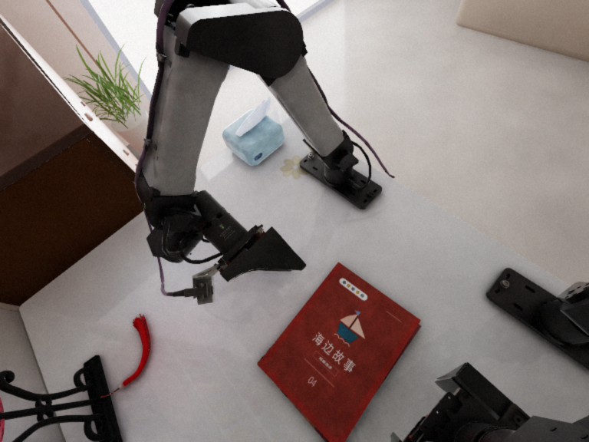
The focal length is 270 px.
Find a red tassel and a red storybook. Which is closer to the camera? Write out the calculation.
Red tassel: pixel (145, 342), depth ≈ 50.3 cm
Red storybook: pixel (344, 327), depth ≈ 45.1 cm
Comparison: 45.1 < 50.3
Closer: red storybook
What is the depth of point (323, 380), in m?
0.418
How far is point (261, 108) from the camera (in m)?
0.645
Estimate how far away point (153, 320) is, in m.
0.532
